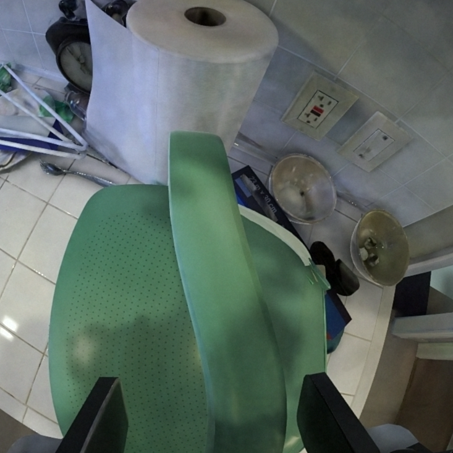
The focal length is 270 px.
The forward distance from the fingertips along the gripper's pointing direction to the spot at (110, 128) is 0.313 m.
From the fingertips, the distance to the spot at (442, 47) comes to 0.381 m.
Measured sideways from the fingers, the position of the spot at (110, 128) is 0.142 m to the left.
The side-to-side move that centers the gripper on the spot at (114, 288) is 0.067 m to the left.
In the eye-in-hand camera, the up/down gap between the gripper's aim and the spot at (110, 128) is 0.178 m up.
